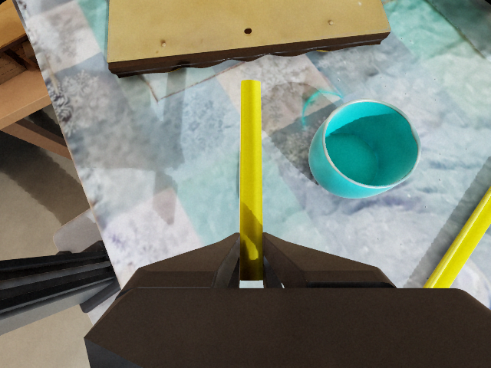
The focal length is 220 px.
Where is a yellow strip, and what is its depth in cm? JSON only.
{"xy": [462, 254], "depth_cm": 18.5}
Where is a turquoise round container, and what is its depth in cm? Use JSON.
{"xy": [390, 148], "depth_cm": 19.8}
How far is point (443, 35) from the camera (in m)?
0.245
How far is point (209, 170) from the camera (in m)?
0.218
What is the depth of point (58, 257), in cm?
48.2
